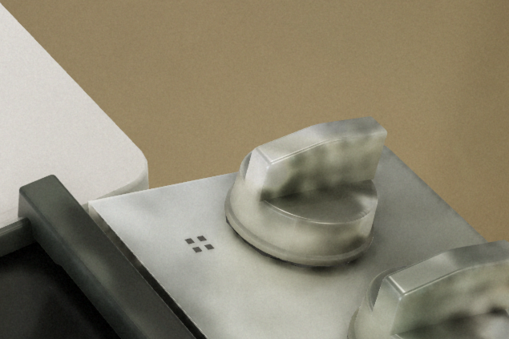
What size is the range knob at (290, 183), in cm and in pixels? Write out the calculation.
True size: about 5.0 cm
Edges: (236, 177), (377, 195)
Apparent size = sqrt((377 - 236)^2 + (195 - 177)^2) = 142 px
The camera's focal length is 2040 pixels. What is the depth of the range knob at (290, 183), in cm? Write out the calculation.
Depth = focal length * true size / apparent size = 2040 * 5.0 / 142 = 71.8 cm
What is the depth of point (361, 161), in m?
0.72
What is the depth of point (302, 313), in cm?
68.1
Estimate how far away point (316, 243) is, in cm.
70.0
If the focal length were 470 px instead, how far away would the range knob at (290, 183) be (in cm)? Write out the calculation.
Depth = focal length * true size / apparent size = 470 * 5.0 / 142 = 16.5 cm
